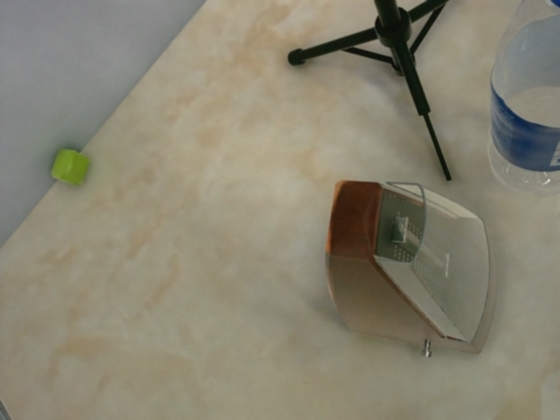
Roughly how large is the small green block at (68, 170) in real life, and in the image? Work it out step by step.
Actual span ≈ 3.3 cm
Endpoints: (65, 182), (75, 151)
Span in the image = √((75 − 65)² + (182 − 151)²) = 33 px
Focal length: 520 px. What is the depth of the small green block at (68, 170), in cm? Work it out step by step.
Depth = focal length × actual span / span in the image = 520 × 3.3 / 33 = 52.0 cm
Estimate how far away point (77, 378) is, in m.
0.48
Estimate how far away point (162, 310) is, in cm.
46.8
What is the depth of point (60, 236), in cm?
53.3
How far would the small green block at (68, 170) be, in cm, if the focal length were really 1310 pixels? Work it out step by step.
Depth = focal length × actual span / span in the image = 1310 × 3.3 / 33 = 131.0 cm
